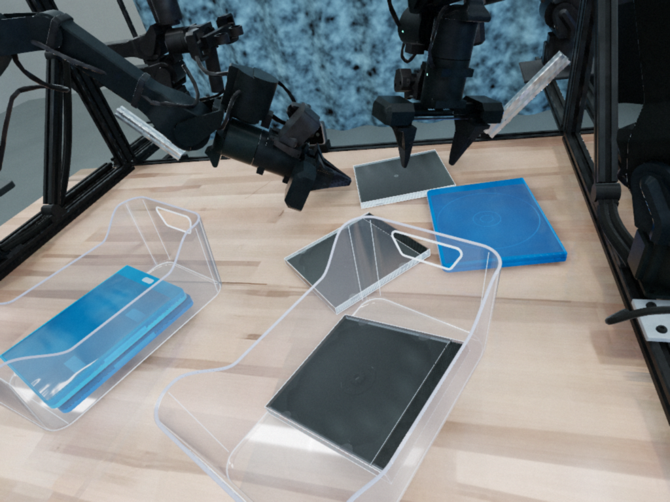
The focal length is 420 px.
* **closer to camera (the clear plastic bin at (228, 453) vs the surface at (573, 88)):** the clear plastic bin at (228, 453)
* **range to the surface at (68, 201):** 33.1 in
* **depth at the dark jewel case at (427, 165):** 26.4 in
* **the surface at (564, 390) range from camera:** 13.8 in
